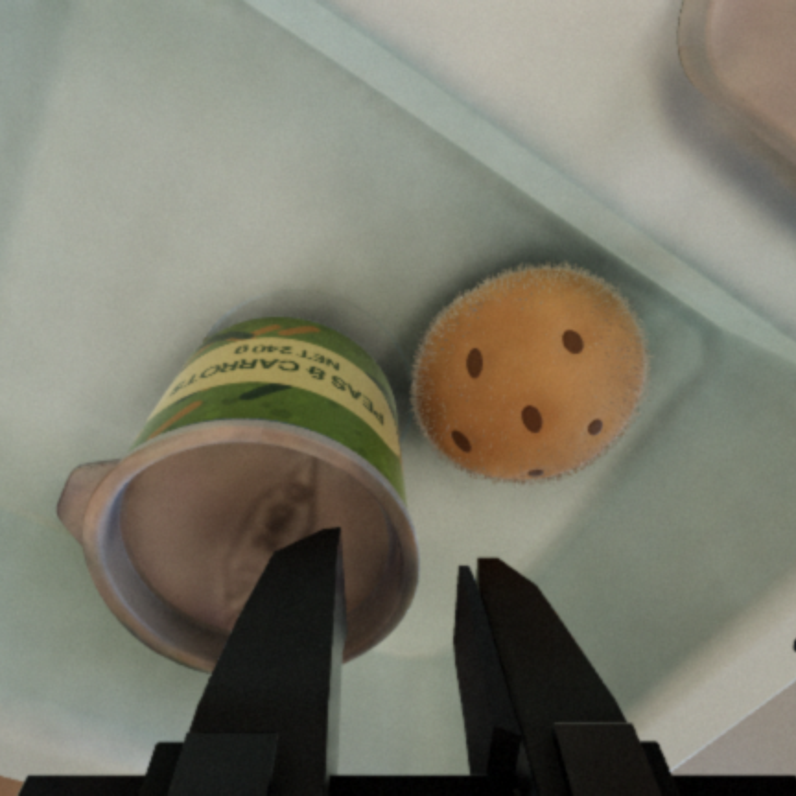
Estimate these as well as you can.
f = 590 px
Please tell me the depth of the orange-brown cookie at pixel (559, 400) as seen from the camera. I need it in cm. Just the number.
13.2

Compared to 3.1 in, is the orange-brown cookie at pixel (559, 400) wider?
no

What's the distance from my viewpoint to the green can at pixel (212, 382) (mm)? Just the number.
121

